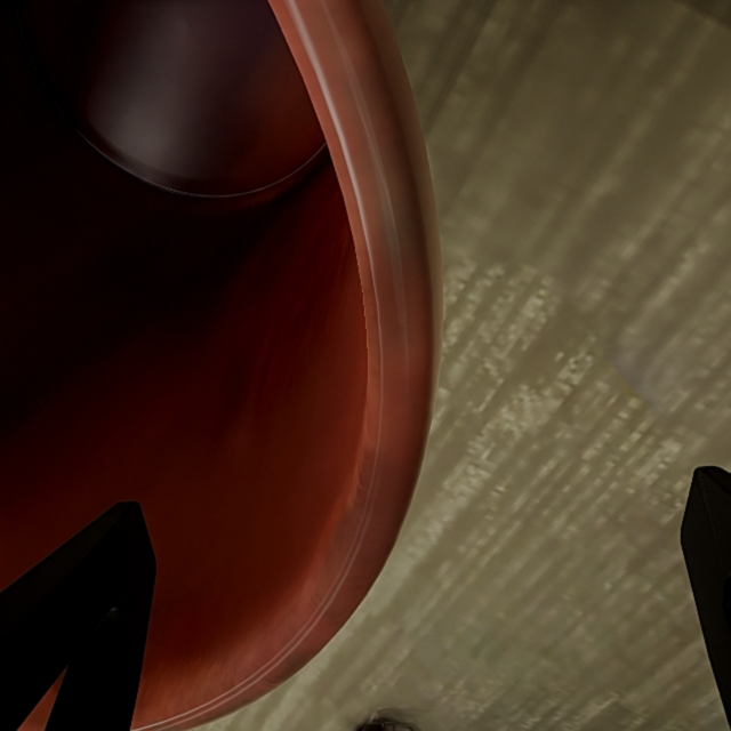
1. Please compute the straight-line distance between the spot at pixel 401,226 and the spot at pixel 1,300. In inches, please. Format: JSON
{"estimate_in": 11.8}
2. How far from the camera would you say the spot at pixel 97,462 is? In inches, please. Format: JSON
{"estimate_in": 12.3}
3. Is the spot at pixel 1,300 in front of the spot at pixel 87,549, as seen from the camera? Format: JSON
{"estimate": false}
4. Taking depth into account, what's the distance between the spot at pixel 57,386 and the spot at pixel 87,549? In inches, please. Format: JSON
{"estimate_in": 10.5}
5. Distance of the spot at pixel 233,601 from camera < 10 inches? Format: JSON
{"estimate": true}
6. In this photo, does the spot at pixel 401,226 lie less than 4 inches from the point the shot was taken from? Format: JSON
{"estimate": false}
7. Taking depth into account, what's the distance between the spot at pixel 721,565 and the spot at pixel 233,601? In inches, please. Format: JSON
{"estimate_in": 5.8}
8. Give me the depth of the spot at pixel 721,565. In inches, please. Format: JSON
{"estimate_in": 3.9}
